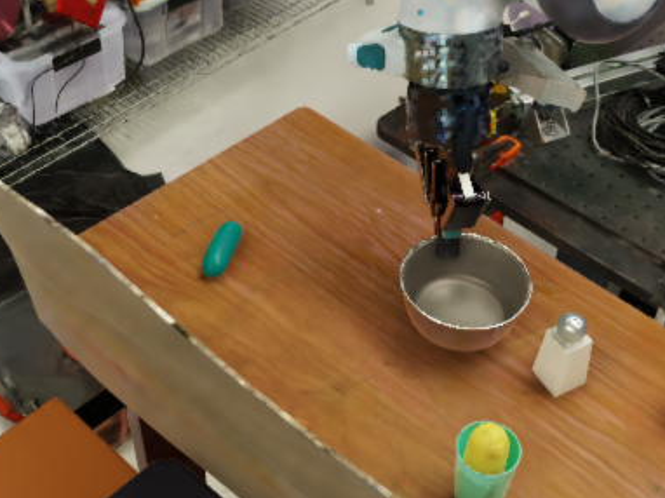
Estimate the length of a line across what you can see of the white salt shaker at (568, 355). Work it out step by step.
True size ≈ 4.2 cm
Edge pixels: (541, 345), (588, 363)
Size in pixels = √((588 − 541)² + (363 − 345)²) = 50 px
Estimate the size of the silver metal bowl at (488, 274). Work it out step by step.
True size ≈ 11.8 cm
Edge pixels: (418, 243), (507, 332)
Size in pixels = √((507 − 418)² + (332 − 243)²) = 126 px
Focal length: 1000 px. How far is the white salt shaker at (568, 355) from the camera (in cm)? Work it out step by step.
Distance = focal length × true size ÷ size in pixels = 1000 × 4.2 ÷ 50 = 84.0 cm
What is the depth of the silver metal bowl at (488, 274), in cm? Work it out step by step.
Distance = focal length × true size ÷ size in pixels = 1000 × 11.8 ÷ 126 = 93.7 cm
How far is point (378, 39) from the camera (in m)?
0.844
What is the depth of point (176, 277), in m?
0.962
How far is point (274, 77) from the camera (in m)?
2.520
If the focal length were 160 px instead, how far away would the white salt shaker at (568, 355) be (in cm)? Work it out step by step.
Distance = focal length × true size ÷ size in pixels = 160 × 4.2 ÷ 50 = 13.4 cm
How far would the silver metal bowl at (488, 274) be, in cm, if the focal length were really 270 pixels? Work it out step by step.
Distance = focal length × true size ÷ size in pixels = 270 × 11.8 ÷ 126 = 25.3 cm
